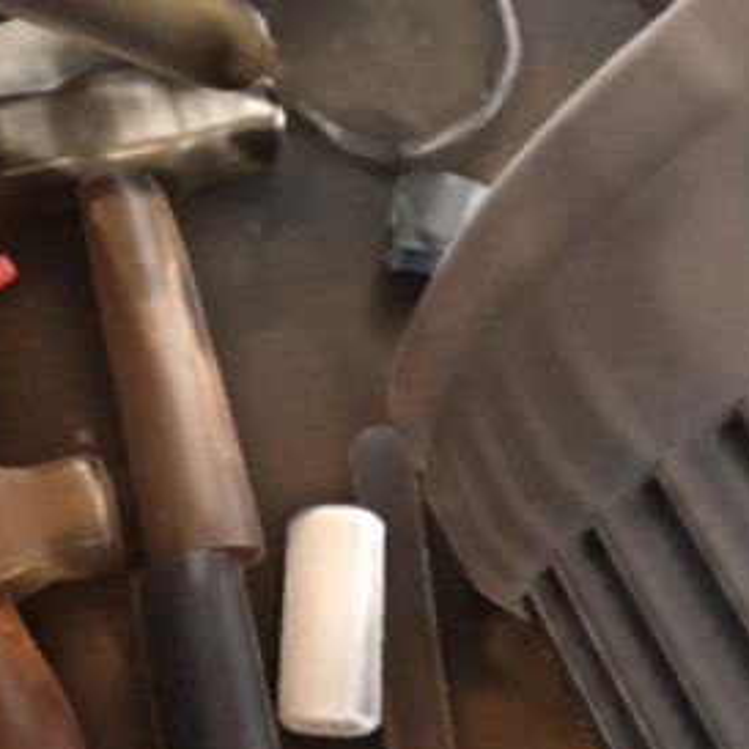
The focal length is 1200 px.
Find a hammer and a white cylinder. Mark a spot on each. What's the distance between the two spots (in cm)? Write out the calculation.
Hammer: at (23, 541), depth: about 28.8 cm
White cylinder: at (338, 544), depth: about 29.0 cm
Difference in the image plane: about 7.6 cm
Depth difference = 29.0 - 28.8 = 0.2 cm
Distance = sqrt(difference in the image plane^2 + depth difference^2) = sqrt(7.6^2 + 0.2^2) = 7.6 cm
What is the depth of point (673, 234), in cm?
15.7
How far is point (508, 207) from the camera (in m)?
0.177
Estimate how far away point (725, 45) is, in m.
0.155
